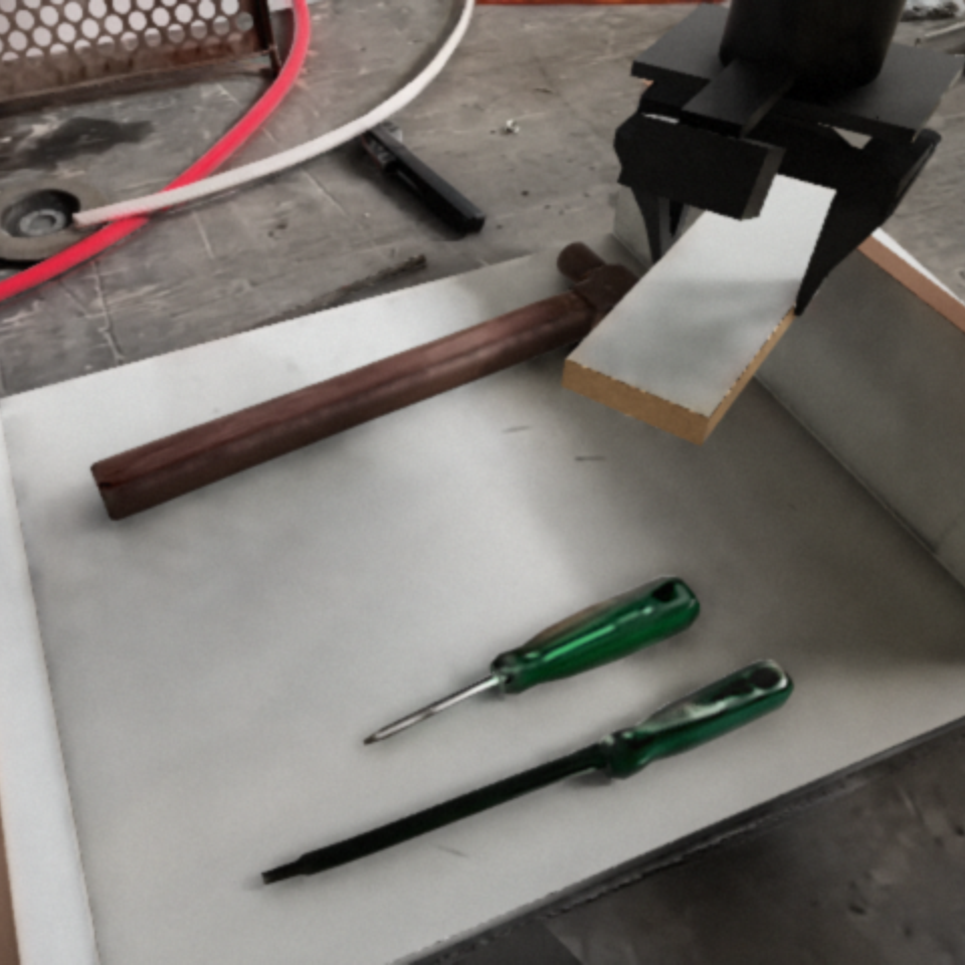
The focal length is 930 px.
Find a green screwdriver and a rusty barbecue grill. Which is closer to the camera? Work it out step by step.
Green screwdriver: pixel (575, 634), depth ≈ 45.1 cm
Rusty barbecue grill: pixel (123, 63), depth ≈ 88.7 cm
Comparison: 45.1 < 88.7
Closer: green screwdriver
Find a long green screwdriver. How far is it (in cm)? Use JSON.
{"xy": [768, 680], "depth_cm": 42.9}
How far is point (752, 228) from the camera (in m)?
0.436
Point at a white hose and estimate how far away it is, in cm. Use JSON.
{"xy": [445, 55], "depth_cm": 89.3}
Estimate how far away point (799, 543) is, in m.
0.507
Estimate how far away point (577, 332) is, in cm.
61.0
